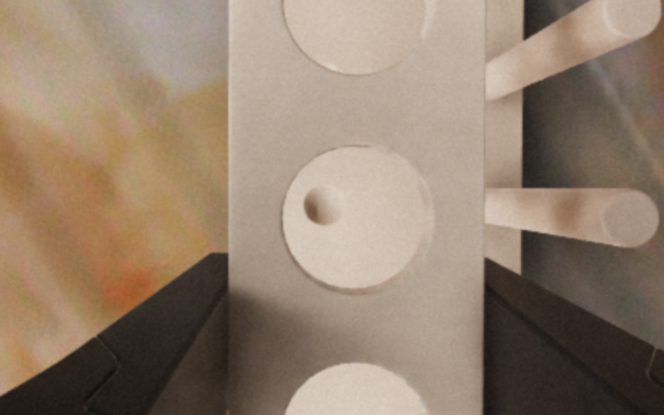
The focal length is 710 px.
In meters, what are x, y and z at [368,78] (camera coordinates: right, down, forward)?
(0.005, -0.017, 0.093)

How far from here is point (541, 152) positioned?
0.19 metres

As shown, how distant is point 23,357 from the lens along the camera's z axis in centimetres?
18.4

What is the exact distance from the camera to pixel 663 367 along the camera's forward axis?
0.07 m

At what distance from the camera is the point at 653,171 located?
0.19 metres

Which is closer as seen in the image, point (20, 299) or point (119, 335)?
point (119, 335)

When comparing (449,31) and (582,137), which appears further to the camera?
(582,137)

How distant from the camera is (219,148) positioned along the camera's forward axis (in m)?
0.19

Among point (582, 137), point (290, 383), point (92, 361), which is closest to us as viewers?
point (92, 361)

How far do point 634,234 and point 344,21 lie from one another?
0.09 m

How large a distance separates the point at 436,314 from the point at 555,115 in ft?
0.37

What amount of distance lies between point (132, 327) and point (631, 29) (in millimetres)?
78

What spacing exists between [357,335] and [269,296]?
1.3 cm

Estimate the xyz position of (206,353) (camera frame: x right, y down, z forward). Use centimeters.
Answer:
(-1.5, 1.7, 8.2)

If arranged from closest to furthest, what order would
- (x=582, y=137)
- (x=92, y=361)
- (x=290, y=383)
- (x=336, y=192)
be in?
(x=92, y=361)
(x=290, y=383)
(x=336, y=192)
(x=582, y=137)

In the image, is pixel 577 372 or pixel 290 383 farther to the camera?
pixel 290 383

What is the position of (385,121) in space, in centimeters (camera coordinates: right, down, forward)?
(0.7, -1.1, 9.4)

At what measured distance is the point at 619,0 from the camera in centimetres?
10.2

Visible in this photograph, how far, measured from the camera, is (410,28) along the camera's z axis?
0.559 ft

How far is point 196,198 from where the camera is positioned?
18.6 cm

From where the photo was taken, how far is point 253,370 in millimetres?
94

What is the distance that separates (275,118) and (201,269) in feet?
0.08

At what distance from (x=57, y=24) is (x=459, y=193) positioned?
0.439ft
